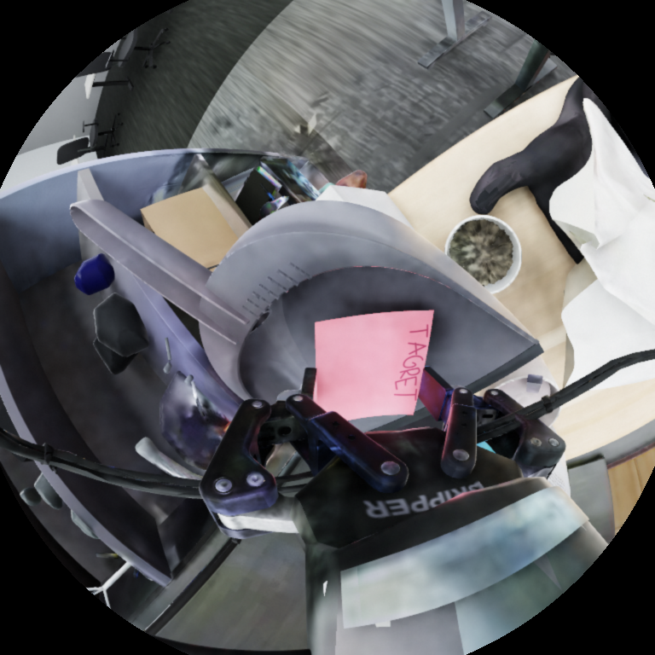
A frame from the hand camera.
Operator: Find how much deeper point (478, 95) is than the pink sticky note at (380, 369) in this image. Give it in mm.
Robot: 470 mm
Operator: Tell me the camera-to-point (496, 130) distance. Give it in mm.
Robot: 163 mm
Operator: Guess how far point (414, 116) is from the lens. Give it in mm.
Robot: 850 mm
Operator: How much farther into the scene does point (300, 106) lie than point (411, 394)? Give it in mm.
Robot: 894 mm
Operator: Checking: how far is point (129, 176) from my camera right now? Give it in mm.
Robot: 494 mm
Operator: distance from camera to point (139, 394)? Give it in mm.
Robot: 632 mm
